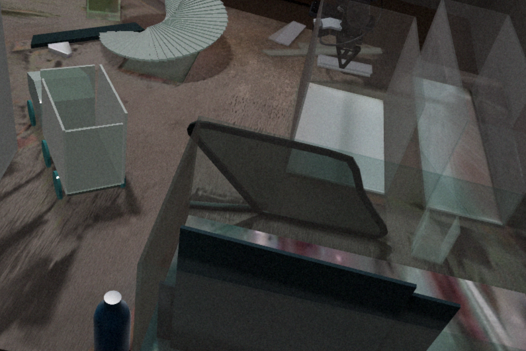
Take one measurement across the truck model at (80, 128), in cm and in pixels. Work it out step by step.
True size ≈ 23.4 cm
Endpoints: (69, 67), (92, 191)
Apparent size = sqrt((92 - 69)^2 + (191 - 67)^2) = 126 px
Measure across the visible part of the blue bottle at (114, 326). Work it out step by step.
True size ≈ 5.1 cm
Endpoints: (93, 326), (131, 326)
Apparent size = 131 - 93 = 38 px
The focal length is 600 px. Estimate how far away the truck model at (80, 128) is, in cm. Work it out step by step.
Distance = focal length * true size / apparent size = 600 * 23.4 / 126 = 111.4 cm
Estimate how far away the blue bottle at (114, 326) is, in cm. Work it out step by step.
Distance = focal length * true size / apparent size = 600 * 5.1 / 38 = 80.5 cm
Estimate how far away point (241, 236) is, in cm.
112.8
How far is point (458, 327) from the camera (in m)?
1.081
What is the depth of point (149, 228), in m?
1.102
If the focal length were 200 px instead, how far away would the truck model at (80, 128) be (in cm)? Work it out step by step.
Distance = focal length * true size / apparent size = 200 * 23.4 / 126 = 37.1 cm
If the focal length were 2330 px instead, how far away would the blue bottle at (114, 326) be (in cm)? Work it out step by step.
Distance = focal length * true size / apparent size = 2330 * 5.1 / 38 = 312.7 cm
